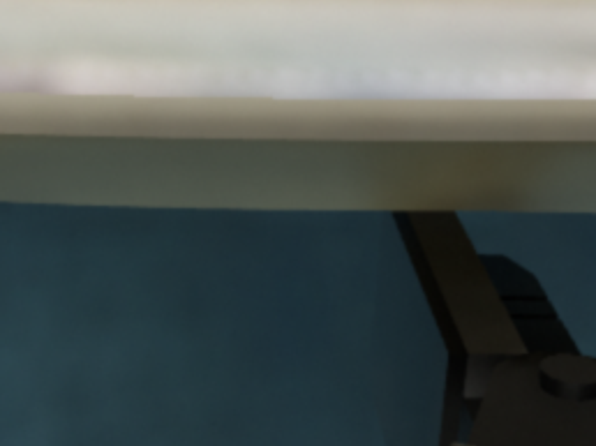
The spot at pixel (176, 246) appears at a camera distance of 21.5cm.
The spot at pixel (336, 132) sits 9.4cm from the camera.
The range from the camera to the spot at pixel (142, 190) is 13.5cm.
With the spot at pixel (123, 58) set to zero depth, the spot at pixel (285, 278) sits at 12.5cm.
